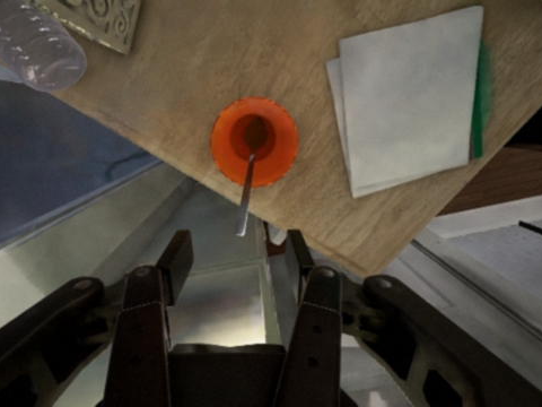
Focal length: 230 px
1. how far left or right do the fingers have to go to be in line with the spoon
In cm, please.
right: 1.4 cm
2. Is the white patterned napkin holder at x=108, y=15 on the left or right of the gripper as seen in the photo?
left
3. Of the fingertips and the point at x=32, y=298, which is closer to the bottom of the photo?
the point at x=32, y=298
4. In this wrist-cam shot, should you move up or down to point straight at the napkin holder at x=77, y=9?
up
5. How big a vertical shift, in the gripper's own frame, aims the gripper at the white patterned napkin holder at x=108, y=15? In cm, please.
up: 15.5 cm
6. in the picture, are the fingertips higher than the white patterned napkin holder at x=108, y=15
no
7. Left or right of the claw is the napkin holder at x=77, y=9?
left
